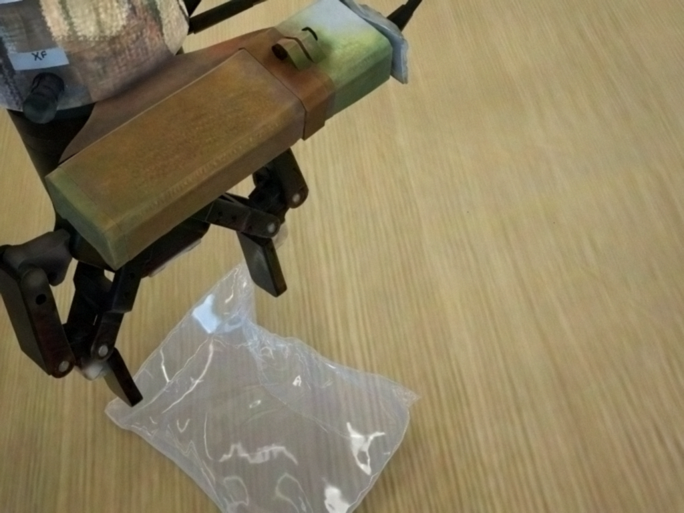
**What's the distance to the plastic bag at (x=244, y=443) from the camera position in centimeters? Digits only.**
58.5

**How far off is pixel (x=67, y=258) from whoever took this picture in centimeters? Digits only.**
48.6

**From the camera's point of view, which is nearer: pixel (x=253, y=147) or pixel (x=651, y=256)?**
pixel (x=253, y=147)

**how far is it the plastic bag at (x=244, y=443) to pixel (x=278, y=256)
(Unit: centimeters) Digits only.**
17.5

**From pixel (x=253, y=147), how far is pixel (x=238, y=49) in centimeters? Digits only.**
4.6

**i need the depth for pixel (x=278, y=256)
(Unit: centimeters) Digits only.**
73.1

